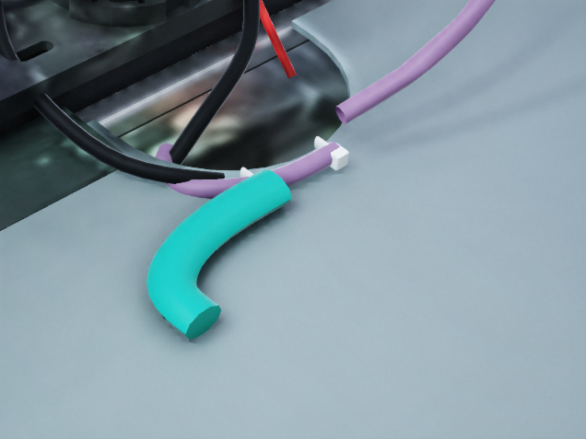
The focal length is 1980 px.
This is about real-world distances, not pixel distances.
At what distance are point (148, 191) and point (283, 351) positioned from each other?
85 mm

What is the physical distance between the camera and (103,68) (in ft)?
2.31

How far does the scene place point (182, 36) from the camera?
0.73 metres

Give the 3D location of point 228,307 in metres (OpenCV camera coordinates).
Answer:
(-0.021, 0.028, 0.635)

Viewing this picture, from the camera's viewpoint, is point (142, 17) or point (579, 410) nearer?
point (579, 410)

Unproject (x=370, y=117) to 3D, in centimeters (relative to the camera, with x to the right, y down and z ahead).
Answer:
(2.8, -3.7, 71.5)

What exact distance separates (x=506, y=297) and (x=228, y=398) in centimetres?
10.5

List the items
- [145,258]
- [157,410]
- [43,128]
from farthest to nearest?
[43,128], [145,258], [157,410]

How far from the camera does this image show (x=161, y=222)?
0.66 meters

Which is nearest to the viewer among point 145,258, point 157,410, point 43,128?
point 157,410

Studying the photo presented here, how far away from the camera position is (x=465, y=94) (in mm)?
730

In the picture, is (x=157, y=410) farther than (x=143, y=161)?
No

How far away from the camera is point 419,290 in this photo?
649mm

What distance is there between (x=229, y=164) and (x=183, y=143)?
0.02 metres

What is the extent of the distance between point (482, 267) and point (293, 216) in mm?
66

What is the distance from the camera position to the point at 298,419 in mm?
602

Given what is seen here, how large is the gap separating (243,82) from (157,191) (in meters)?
0.09

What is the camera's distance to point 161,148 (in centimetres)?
69.9

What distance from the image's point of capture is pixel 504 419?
61.0 centimetres

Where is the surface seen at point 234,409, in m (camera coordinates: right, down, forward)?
(-0.018, 0.058, 0.603)

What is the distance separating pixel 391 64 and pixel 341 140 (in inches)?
1.98

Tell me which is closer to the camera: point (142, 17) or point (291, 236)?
point (291, 236)

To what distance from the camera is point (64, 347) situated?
24.24 inches
